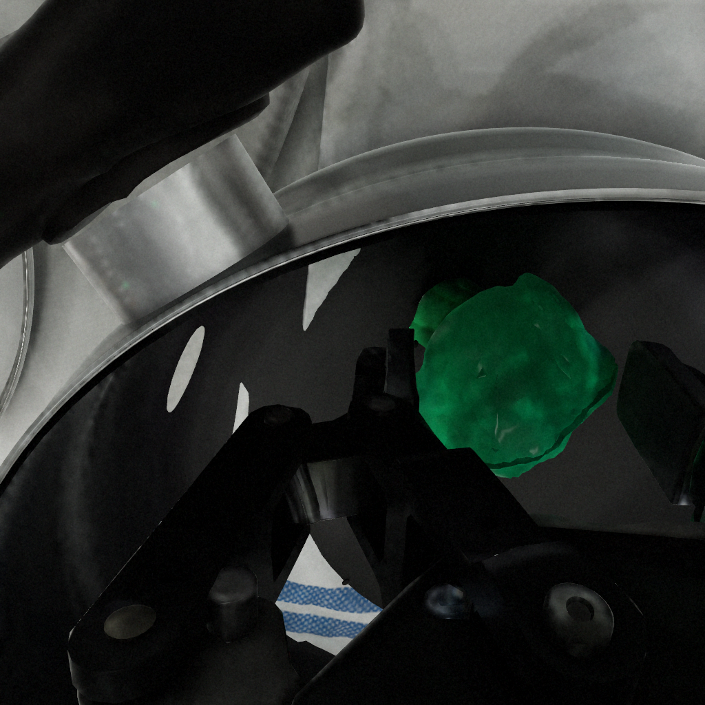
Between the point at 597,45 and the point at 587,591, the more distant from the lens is the point at 597,45.
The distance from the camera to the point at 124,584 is 3.2 in.
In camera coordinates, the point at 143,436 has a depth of 8.4 in.
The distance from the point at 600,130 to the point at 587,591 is 5.7 in.
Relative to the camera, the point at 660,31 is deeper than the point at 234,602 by 3.5 in.
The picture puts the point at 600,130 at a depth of 7.1 in.
